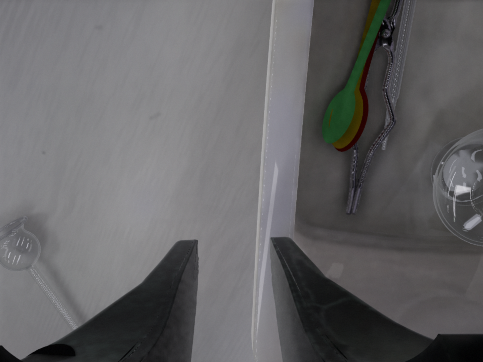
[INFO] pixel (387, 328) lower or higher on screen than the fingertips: Lower.
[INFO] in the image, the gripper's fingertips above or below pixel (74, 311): Above.
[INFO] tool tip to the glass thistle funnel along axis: 0.122m.
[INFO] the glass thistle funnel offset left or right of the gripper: Left 0.146m.
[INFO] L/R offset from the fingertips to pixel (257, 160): Right 0.017m.
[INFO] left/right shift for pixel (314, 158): Right 0.058m.
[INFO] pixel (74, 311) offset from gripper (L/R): Left 0.125m.
